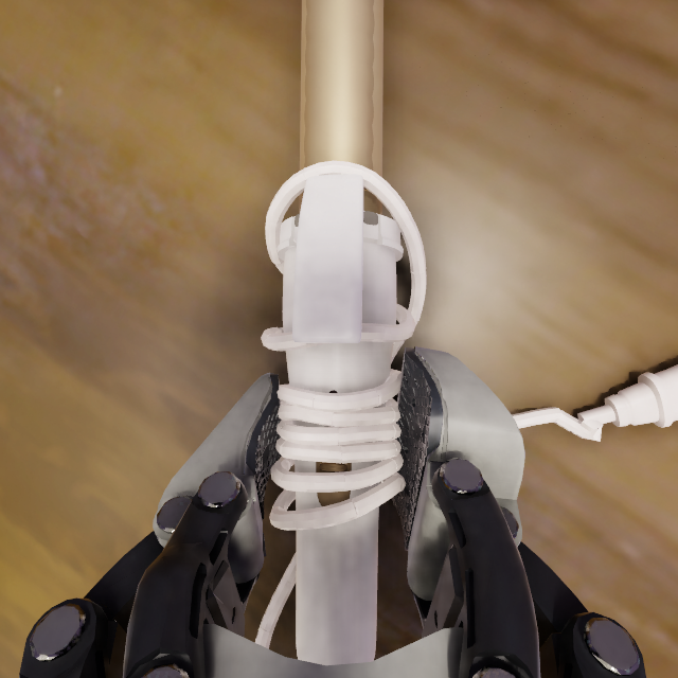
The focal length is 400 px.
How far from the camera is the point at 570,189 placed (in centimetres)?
13.5

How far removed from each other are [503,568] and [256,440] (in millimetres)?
60

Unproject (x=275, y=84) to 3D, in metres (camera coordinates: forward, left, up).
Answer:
(0.143, 0.022, 0.091)

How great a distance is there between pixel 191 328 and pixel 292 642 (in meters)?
0.121

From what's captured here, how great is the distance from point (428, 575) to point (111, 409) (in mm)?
126

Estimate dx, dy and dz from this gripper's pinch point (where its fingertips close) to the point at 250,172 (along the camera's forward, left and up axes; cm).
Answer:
(1.3, 3.2, 7.4)

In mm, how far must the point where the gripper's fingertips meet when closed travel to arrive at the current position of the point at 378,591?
79

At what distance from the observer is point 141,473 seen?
0.152 m

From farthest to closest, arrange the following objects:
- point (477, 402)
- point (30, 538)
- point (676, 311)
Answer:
point (30, 538), point (676, 311), point (477, 402)

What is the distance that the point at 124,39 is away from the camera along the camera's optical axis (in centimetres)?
14.8

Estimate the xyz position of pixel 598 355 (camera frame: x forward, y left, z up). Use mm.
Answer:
(136, -87, -6)

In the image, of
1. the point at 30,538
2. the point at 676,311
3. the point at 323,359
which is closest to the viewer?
the point at 323,359

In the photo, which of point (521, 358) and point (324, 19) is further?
point (521, 358)

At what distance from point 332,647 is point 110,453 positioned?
4.09 inches

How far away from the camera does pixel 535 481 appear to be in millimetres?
139

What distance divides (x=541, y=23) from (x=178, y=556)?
0.597 ft

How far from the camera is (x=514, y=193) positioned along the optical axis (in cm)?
13.7

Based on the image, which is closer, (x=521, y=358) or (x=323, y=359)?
(x=323, y=359)

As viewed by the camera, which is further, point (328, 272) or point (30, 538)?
point (30, 538)

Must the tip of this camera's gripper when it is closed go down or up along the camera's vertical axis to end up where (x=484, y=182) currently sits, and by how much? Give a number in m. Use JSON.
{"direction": "up", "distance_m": 0.067}

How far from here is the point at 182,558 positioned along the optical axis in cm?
6.3

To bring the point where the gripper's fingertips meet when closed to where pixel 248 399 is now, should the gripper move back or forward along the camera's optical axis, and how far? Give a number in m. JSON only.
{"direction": "back", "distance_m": 0.022}

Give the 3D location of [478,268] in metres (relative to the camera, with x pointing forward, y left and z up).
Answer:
(0.139, -0.048, 0.024)

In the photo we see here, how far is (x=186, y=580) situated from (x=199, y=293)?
0.106m

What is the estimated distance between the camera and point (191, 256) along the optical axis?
0.148 meters

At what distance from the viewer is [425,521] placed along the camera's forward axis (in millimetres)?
83

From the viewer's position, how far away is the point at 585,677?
63 millimetres
